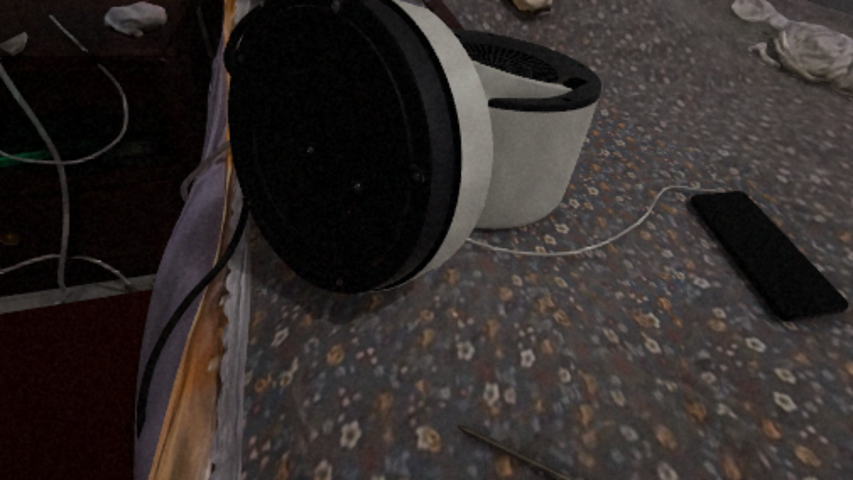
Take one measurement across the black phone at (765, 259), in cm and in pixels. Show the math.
Physical size: about 15.3 cm
Edge pixels: (704, 194), (819, 315)
Apparent size = sqrt((819 - 704)^2 + (315 - 194)^2) = 167 px
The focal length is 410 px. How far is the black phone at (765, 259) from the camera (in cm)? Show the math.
Depth = focal length * physical size / apparent size = 410 * 15.3 / 167 = 37.6 cm
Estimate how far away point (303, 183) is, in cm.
26.8
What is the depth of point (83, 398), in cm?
45.1
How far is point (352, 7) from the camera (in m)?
0.216
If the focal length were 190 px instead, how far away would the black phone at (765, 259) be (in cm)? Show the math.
Depth = focal length * physical size / apparent size = 190 * 15.3 / 167 = 17.4 cm
